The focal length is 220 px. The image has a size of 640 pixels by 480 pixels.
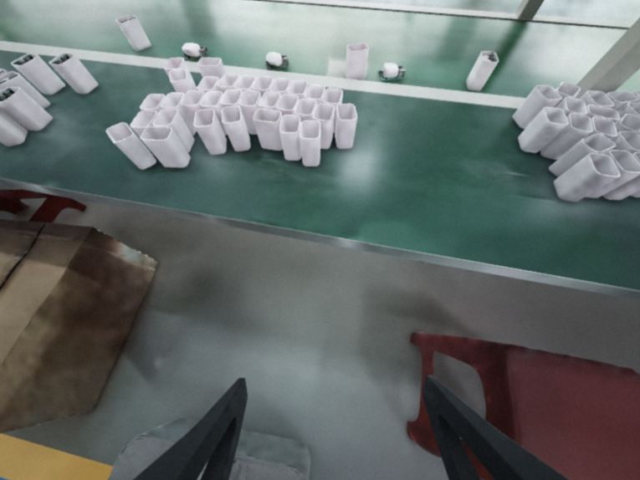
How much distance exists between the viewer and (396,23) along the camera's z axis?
2.072ft

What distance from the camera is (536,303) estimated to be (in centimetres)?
100.4

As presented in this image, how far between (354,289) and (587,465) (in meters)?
0.732

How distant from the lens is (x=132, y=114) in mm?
437

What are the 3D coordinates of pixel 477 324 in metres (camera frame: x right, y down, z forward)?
(0.682, 0.369, 0.962)

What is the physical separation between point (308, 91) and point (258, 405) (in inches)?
39.67

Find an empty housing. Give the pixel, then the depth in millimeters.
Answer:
(146, 158), 358 millimeters

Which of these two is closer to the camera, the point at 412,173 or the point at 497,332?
the point at 412,173

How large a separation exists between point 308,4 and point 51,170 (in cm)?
81.3

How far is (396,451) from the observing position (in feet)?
2.531

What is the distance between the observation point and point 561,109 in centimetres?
35.2

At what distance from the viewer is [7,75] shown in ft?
1.338

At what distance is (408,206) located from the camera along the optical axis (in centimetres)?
33.3

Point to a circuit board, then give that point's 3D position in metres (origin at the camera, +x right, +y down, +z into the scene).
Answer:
(394, 74), at (0.164, -0.364, 0.490)

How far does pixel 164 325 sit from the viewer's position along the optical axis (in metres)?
0.964

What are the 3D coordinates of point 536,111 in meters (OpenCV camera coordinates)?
(0.375, -0.222, 0.384)

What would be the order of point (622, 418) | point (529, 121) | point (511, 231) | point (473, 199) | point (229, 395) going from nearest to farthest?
1. point (229, 395)
2. point (511, 231)
3. point (473, 199)
4. point (529, 121)
5. point (622, 418)

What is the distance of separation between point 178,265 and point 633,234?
1382 mm

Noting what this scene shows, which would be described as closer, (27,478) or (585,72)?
(585,72)
